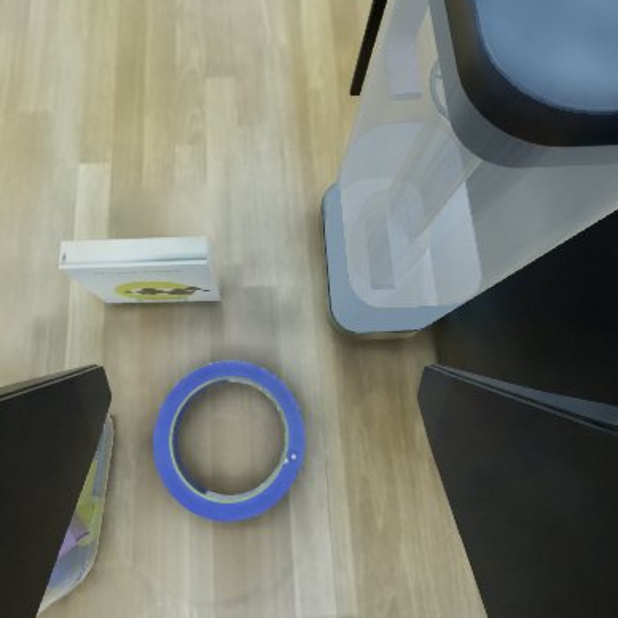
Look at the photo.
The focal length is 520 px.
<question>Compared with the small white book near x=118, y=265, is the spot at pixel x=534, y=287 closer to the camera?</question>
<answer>yes</answer>
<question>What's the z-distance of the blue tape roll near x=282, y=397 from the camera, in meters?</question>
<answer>Around 0.370m.</answer>
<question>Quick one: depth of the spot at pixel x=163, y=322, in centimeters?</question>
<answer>It's roughly 39.8cm from the lens.</answer>
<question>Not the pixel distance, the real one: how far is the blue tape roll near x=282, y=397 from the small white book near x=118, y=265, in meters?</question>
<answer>They're about 0.144m apart.</answer>
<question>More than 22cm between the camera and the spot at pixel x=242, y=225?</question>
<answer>yes</answer>
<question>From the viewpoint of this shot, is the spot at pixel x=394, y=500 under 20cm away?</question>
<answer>no</answer>
